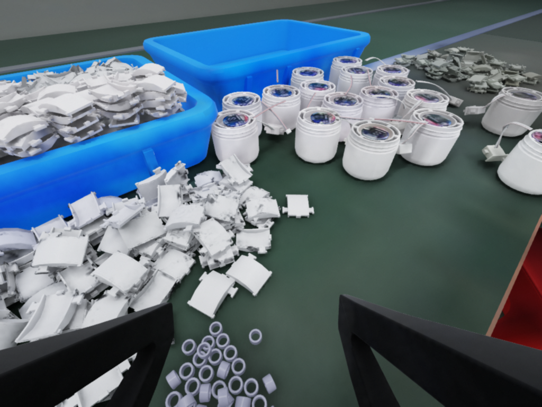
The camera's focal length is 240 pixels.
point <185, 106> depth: 29.1 cm
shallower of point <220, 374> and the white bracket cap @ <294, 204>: Point <220, 374>
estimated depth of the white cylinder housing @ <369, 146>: 24.9 cm
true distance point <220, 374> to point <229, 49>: 64.0 cm
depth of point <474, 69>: 50.6 cm
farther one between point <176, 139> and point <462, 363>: Point <176, 139>
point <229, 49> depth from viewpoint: 57.8 cm
